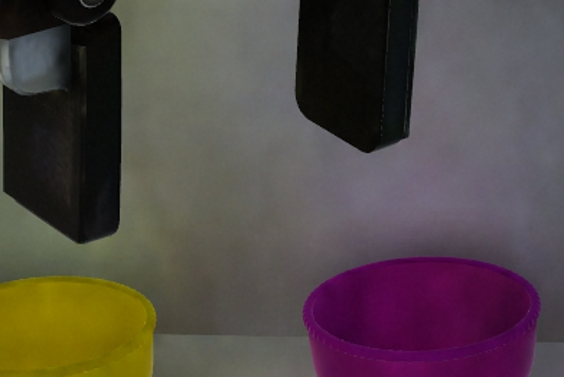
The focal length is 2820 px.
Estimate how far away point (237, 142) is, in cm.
75.9
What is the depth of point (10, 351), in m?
0.75
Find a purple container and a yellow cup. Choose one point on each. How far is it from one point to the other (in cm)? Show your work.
Purple container: pixel (456, 351), depth ≈ 68.1 cm
Yellow cup: pixel (12, 364), depth ≈ 74.7 cm
Difference in the image plane ≈ 10.9 cm
Depth difference = 74.7 - 68.1 = 6.6 cm
Total distance = √(difference in the image plane² + depth difference²) = √(10.9² + 6.6²) = 12.7 cm
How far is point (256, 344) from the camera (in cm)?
77.7
